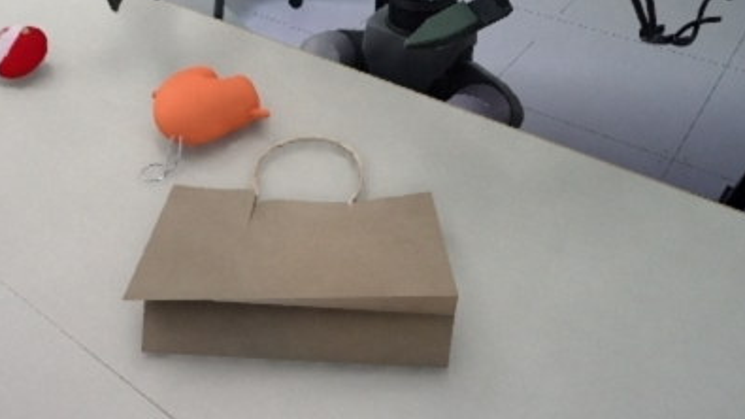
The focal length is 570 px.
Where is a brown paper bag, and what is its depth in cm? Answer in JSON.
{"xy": [357, 295], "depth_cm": 34.4}
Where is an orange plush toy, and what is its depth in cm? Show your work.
Position in the image: (204, 108)
Edge pixels: (167, 79), (204, 143)
Size in pixels = √((204 − 167)² + (143 − 79)²) = 74 px
Real size ≈ 7.1 cm
Distance = focal length × real size / size in pixels = 570 × 7.1 / 74 = 54.7 cm
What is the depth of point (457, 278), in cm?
42.8
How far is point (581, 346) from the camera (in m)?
0.387
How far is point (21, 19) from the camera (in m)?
0.712
